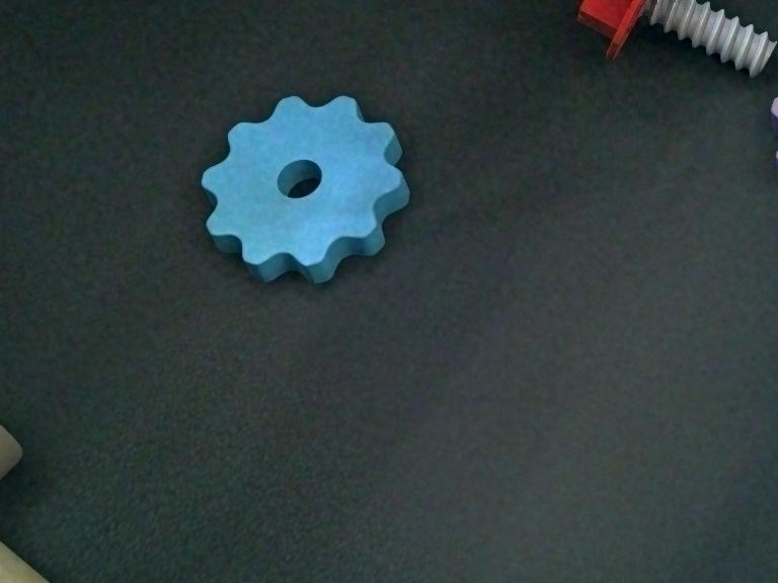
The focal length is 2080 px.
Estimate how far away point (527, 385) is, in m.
0.49
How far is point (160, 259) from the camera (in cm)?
53.2
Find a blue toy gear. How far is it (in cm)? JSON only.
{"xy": [332, 214], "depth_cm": 51.4}
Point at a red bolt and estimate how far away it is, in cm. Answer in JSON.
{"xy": [704, 25], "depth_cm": 51.0}
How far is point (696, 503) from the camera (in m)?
0.46
